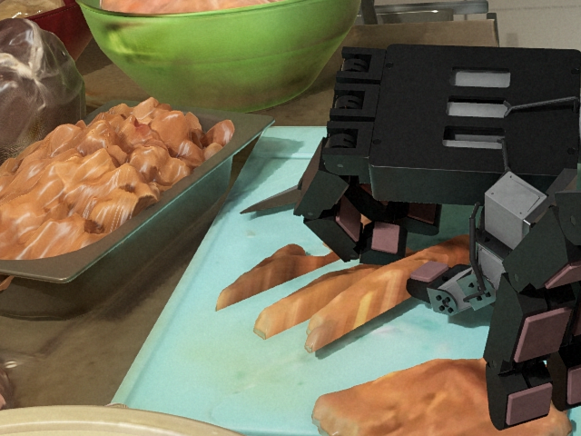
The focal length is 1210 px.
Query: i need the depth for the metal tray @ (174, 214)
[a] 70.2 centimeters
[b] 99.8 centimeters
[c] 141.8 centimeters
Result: b
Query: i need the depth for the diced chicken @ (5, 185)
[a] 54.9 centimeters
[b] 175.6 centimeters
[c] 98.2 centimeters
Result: c
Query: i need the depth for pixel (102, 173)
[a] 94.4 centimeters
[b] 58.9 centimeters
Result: a
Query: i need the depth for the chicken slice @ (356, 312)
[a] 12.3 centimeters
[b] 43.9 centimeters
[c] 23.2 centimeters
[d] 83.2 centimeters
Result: d
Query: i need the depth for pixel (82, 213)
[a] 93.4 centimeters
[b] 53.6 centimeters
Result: a
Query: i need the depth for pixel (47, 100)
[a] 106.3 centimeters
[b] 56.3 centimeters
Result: a
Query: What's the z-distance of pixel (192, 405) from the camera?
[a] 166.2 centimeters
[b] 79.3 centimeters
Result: b
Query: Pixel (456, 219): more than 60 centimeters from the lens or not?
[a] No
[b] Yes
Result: b
